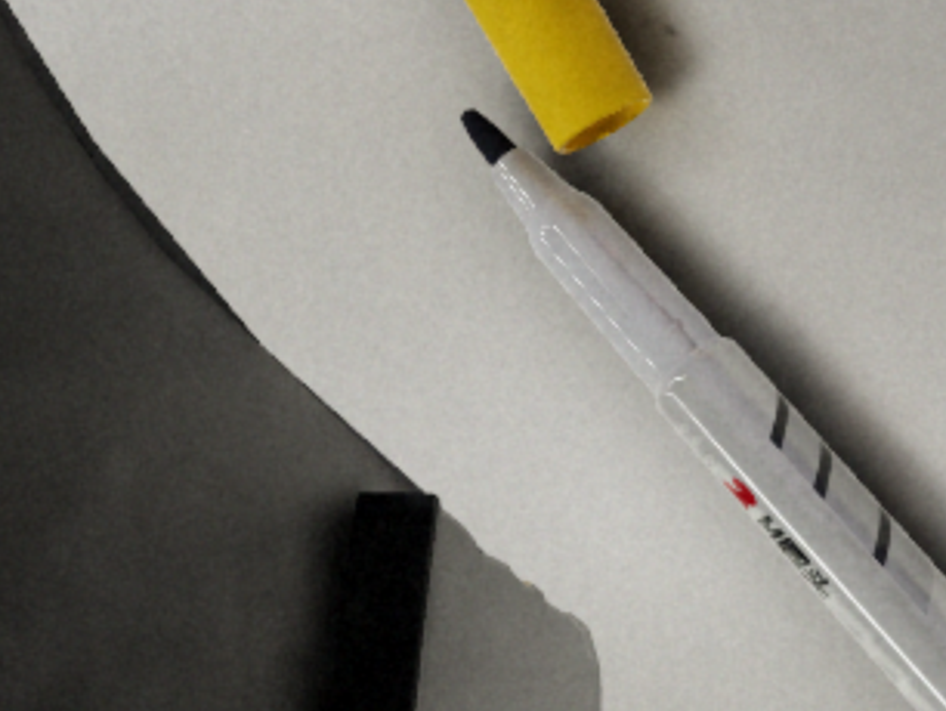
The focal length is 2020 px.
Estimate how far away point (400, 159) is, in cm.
22.0
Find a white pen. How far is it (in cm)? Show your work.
Location: (805, 511)
Edge pixels: (850, 631), (930, 560)
Span in pixels = √((930 - 850)² + (631 - 560)²) = 107 px
True span ≈ 1.0 cm
Depth = focal length · true span / span in pixels = 2020 · 1.0 / 107 = 18.9 cm
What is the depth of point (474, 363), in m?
0.221
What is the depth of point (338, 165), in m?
0.225
